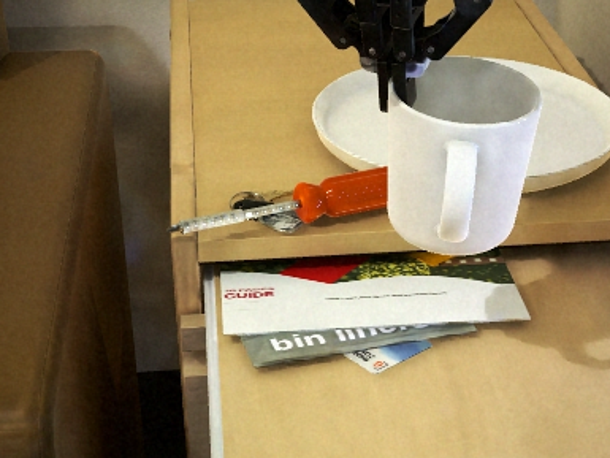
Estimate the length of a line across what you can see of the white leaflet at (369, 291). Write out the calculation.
True span ≈ 21.2 cm
Edges: (221, 300), (514, 284)
Apparent span = sqrt((514 - 221)^2 + (300 - 284)^2) = 293 px
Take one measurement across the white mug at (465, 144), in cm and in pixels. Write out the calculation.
True span ≈ 12.6 cm
Edges: (465, 57), (465, 255)
Apparent span = 255 - 57 = 198 px
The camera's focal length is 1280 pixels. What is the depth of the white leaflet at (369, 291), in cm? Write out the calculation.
Distance = focal length * true span / apparent span = 1280 * 21.2 / 293 = 92.6 cm
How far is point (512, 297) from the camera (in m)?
0.922
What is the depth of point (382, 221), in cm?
96.0
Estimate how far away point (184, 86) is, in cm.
117.1
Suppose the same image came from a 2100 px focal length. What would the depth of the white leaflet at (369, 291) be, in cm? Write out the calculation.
Distance = focal length * true span / apparent span = 2100 * 21.2 / 293 = 151.9 cm
